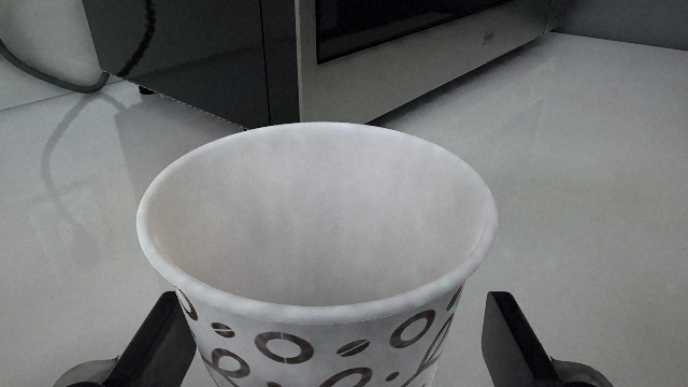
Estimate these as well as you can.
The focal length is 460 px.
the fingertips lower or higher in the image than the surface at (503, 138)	lower
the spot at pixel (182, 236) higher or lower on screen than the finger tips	higher
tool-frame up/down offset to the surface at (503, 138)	0.6 in down
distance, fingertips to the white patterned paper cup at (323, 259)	1.1 in
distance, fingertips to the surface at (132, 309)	5.5 in
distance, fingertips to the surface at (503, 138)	12.6 in
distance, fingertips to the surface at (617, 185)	11.4 in
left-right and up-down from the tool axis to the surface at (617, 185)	8.2 in right, 1.3 in down
